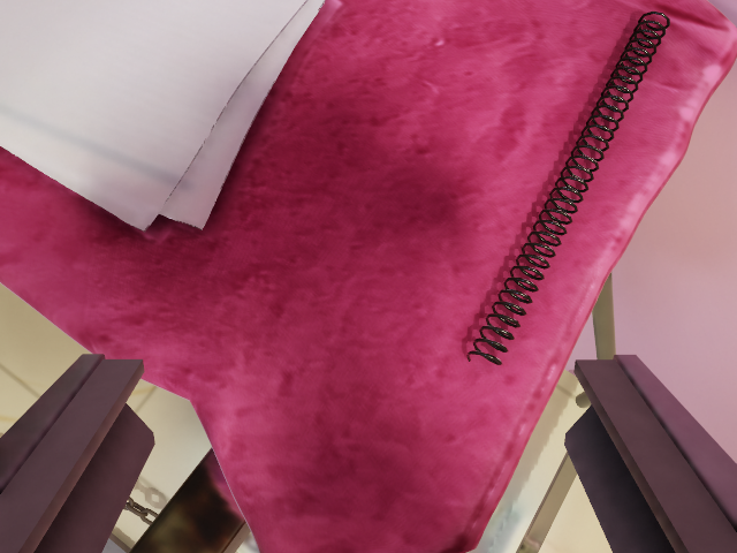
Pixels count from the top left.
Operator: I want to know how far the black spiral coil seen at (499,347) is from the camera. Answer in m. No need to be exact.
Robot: Close to 0.27 m.
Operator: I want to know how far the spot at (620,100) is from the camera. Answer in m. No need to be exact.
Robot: About 0.32 m.
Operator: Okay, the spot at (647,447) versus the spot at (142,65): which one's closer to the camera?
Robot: That's the spot at (647,447).
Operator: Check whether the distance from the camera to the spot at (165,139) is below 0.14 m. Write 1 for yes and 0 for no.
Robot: 0
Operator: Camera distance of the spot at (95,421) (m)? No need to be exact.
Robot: Its depth is about 0.11 m.
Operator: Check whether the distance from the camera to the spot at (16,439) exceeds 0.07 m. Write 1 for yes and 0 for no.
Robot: 1
